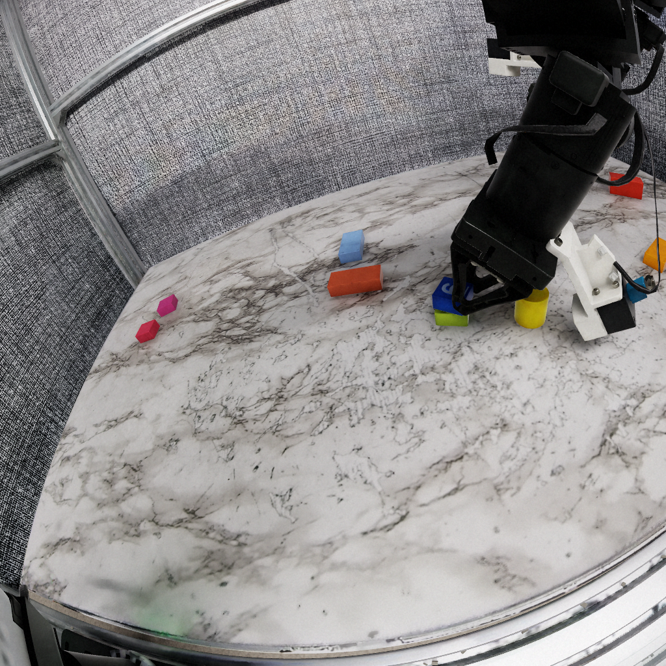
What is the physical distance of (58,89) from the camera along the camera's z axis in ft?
1.346

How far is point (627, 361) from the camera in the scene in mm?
195

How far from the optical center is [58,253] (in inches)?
19.41

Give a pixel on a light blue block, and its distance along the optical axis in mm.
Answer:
(354, 248), 414 mm

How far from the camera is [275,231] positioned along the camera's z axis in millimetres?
583

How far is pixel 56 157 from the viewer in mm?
464

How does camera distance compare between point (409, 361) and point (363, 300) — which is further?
point (363, 300)

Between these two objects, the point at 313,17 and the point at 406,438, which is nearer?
the point at 406,438

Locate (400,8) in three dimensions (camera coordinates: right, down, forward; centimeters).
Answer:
(13.6, -65.7, 43.1)

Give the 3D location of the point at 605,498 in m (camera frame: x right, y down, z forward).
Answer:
(0.170, 0.103, 0.139)

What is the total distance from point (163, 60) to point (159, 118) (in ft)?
0.434

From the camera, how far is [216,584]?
0.176m

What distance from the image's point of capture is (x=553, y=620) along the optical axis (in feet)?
0.353

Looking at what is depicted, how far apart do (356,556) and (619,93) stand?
294 millimetres

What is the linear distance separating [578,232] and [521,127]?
11.54 inches

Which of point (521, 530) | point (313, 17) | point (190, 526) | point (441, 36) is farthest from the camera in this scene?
point (441, 36)

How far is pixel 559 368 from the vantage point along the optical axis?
0.717 ft

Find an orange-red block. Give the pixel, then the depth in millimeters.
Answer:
[372, 283], 353 millimeters

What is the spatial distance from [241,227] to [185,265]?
144mm
